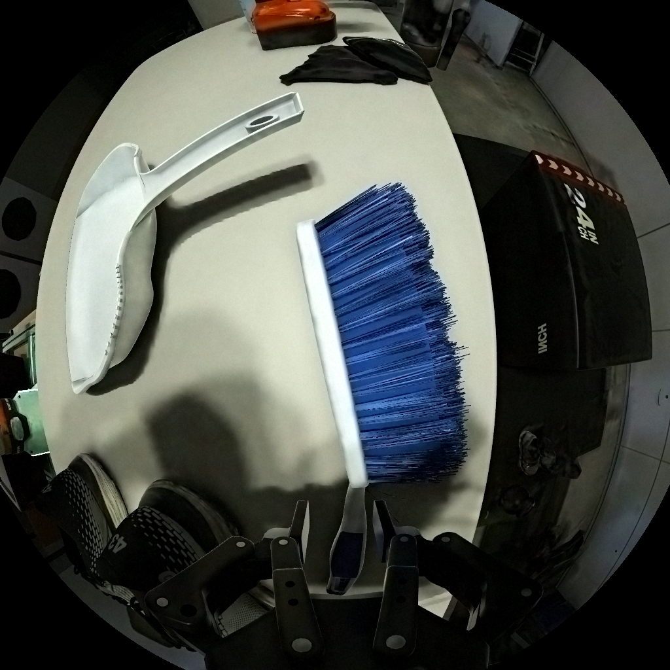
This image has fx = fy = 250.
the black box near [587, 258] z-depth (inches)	19
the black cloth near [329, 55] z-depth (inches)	6
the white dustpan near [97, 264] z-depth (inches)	7
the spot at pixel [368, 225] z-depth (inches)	5
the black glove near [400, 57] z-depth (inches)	6
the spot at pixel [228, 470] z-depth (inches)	6
